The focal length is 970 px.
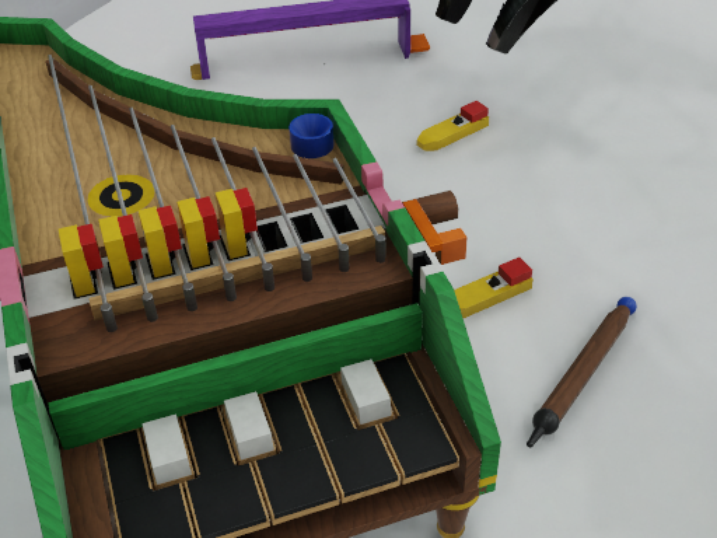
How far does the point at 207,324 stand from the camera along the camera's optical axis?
15.90 inches

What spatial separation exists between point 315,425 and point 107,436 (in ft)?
0.280

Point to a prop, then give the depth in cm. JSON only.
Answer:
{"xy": [602, 341], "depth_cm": 51.6}

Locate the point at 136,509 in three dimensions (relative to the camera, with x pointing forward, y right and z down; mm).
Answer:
(375, -86, 93)

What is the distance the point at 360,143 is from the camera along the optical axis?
0.469 metres

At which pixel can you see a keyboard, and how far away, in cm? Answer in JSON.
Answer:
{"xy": [174, 471], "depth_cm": 38.2}

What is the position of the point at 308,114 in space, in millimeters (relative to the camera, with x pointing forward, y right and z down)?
(492, -25, -78)

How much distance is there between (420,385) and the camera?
41.6 cm

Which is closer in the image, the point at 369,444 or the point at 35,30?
the point at 369,444

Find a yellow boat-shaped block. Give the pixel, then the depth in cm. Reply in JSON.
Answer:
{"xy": [453, 132], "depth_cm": 66.1}

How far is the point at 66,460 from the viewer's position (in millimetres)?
390

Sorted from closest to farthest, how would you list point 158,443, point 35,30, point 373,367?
point 158,443 < point 373,367 < point 35,30

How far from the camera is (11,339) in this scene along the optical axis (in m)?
0.381

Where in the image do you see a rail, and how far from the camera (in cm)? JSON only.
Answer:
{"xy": [273, 17], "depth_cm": 70.8}

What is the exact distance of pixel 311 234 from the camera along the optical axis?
0.461 metres

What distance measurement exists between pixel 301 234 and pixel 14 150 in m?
0.159

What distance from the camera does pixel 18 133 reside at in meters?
0.506

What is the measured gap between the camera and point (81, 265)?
407mm

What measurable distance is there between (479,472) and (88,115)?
0.923ft

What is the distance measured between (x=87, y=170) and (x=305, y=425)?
179mm

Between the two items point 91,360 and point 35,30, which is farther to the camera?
point 35,30
